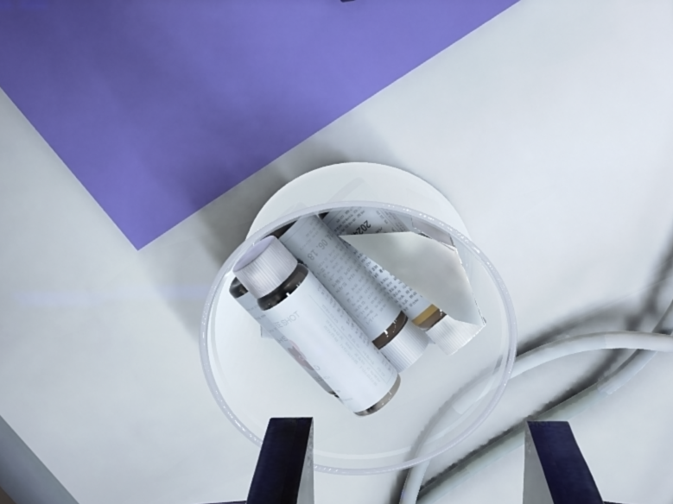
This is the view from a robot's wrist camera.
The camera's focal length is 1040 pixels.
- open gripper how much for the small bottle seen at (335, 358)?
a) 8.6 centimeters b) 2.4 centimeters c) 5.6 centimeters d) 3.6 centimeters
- b) 2.4 centimeters
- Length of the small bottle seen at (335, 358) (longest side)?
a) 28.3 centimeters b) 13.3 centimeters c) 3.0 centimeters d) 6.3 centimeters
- d) 6.3 centimeters
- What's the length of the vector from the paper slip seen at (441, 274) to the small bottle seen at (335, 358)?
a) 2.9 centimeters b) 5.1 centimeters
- b) 5.1 centimeters
